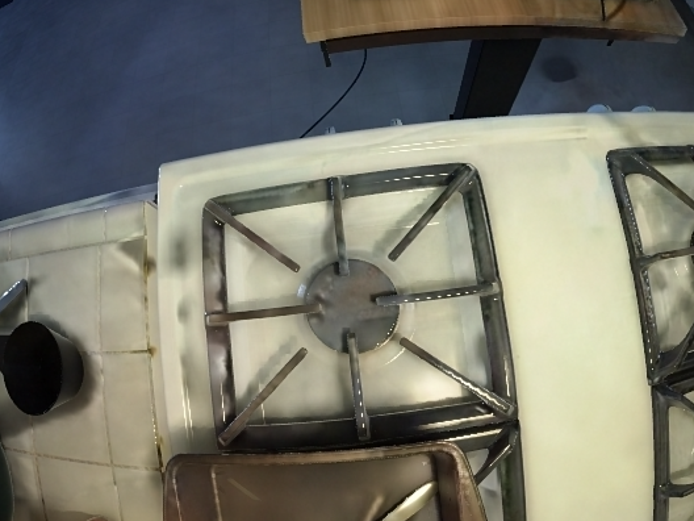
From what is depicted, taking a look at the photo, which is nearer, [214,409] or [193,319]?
[214,409]

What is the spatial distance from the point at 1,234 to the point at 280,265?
0.360 m

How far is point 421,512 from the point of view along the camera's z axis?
29.3cm

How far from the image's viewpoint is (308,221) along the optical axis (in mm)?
393

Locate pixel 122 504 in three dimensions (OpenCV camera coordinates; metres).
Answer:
(-0.215, 0.236, 0.328)

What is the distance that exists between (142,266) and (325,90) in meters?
1.244

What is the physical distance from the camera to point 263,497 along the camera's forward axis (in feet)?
1.004

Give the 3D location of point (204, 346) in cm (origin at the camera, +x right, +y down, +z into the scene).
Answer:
(-12.7, 7.7, 36.3)

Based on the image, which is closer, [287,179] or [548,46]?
[287,179]

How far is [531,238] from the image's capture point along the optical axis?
35.8cm

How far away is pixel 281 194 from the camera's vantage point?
37.8 centimetres

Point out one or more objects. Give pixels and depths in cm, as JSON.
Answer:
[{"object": "burner grate", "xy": [214, 328], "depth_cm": 35.8}, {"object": "small black container", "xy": [34, 363], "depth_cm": 35.6}, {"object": "silver spoon", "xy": [418, 499], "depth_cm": 29.0}, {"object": "silver fork", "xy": [9, 294], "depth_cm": 38.2}]

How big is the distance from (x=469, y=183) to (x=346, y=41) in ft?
0.966

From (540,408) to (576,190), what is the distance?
20.4 centimetres

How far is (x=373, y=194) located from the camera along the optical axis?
0.378 m

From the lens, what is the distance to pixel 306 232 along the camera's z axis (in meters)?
0.401

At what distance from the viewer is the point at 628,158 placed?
0.344m
